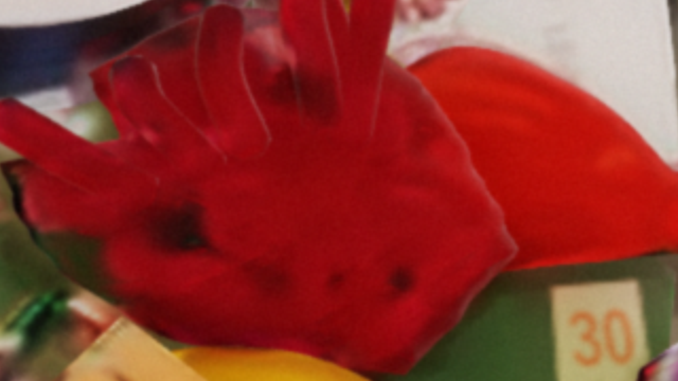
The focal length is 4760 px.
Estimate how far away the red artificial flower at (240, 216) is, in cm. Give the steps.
Physical size ≈ 6.9 cm
Edges: (93, 294), (442, 110)
Size in pixels = √((442 - 93)² + (294 - 110)²) = 395 px
Depth = focal length × physical size / size in pixels = 4760 × 6.9 / 395 = 83.1 cm
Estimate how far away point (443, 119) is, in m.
0.840
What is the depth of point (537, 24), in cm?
88.4
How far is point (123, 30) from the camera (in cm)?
87.2
